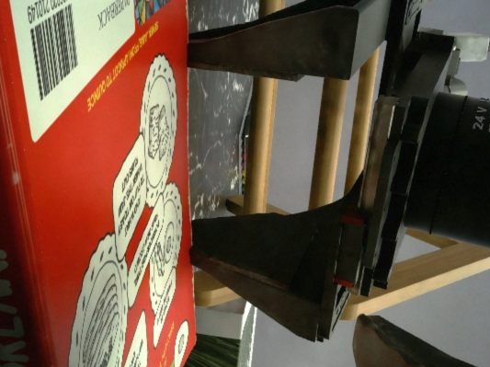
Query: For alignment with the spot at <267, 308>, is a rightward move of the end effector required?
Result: yes
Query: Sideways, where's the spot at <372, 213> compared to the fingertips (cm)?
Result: 5.9 centimeters right
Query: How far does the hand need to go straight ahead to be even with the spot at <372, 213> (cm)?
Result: about 5.1 centimeters
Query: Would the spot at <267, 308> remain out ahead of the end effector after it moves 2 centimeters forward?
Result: yes
